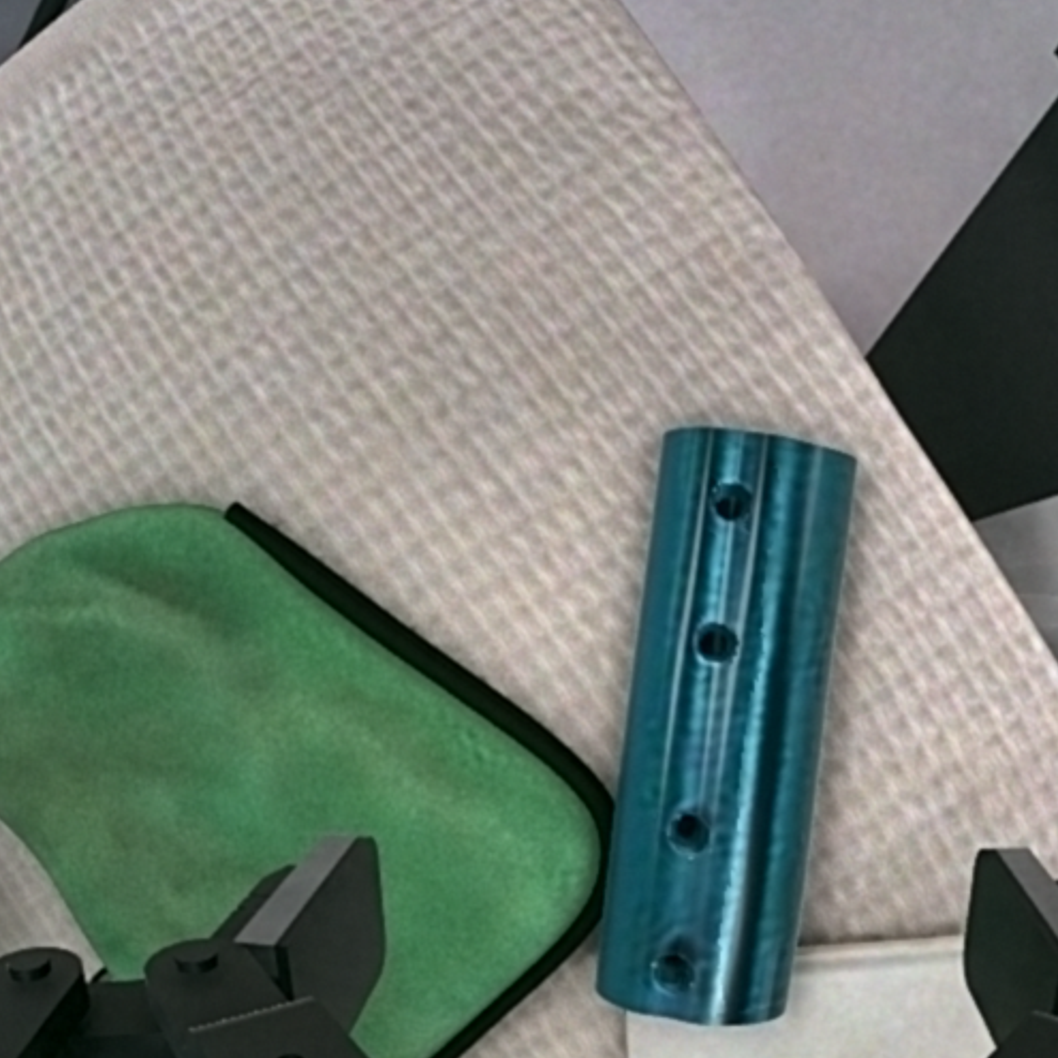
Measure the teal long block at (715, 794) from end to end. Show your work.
True span ≈ 17.1 cm
Endpoints: (687, 1023), (761, 431)
Span in the image = sqrt((761 - 687)^2 + (1023 - 431)^2) = 597 px
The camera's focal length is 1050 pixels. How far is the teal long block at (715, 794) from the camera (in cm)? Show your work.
Distance from the camera = focal length * true span / span in the image = 1050 * 17.1 / 597 = 30.1 cm
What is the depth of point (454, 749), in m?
0.31
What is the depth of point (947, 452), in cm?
68.0
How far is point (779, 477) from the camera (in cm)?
29.4
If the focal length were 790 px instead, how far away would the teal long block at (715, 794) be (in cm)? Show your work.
Distance from the camera = focal length * true span / span in the image = 790 * 17.1 / 597 = 22.6 cm
